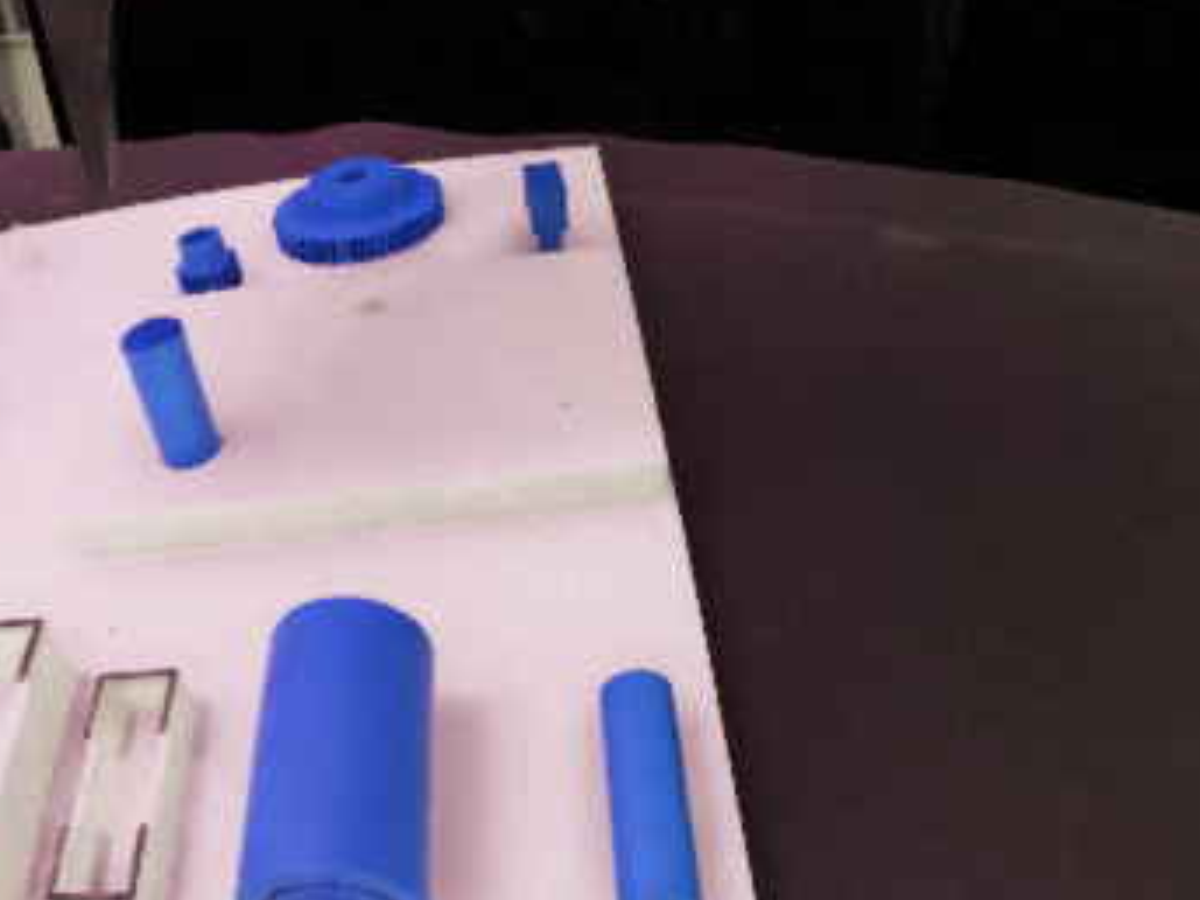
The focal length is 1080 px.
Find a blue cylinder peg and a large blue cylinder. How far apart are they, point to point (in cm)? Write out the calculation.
Blue cylinder peg: pixel (169, 355), depth ≈ 23.7 cm
Large blue cylinder: pixel (365, 859), depth ≈ 16.0 cm
Offset across the image ≈ 11.3 cm
Depth offset = 23.7 - 16.0 = 7.7 cm
Distance = sqrt(offset across the image^2 + depth offset^2) = sqrt(11.3^2 + 7.7^2) = 13.7 cm
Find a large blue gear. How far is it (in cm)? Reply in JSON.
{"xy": [365, 194], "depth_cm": 34.9}
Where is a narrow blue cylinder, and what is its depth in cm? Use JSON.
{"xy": [652, 768], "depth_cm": 18.7}
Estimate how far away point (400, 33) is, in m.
0.81
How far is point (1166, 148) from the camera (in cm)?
74.7
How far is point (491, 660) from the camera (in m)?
0.23
